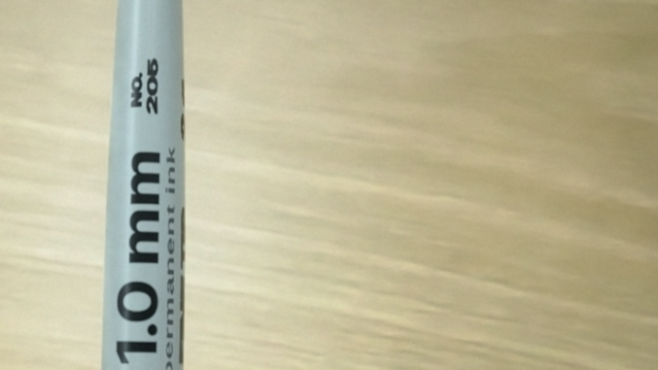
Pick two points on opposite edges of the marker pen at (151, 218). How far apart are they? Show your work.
Actual size ≈ 1.1 cm
Opposite edges: (105, 217), (185, 219)
Size in pixels = √((185 - 105)² + (219 - 217)²) = 80 px
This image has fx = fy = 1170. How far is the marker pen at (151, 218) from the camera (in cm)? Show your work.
Distance from the camera = focal length × actual size / size in pixels = 1170 × 1.1 / 80 = 16.1 cm
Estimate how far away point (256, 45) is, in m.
0.273
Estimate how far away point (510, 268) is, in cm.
29.6
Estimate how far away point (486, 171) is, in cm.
28.6
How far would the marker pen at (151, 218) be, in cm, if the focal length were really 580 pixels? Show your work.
Distance from the camera = focal length × actual size / size in pixels = 580 × 1.1 / 80 = 8.0 cm
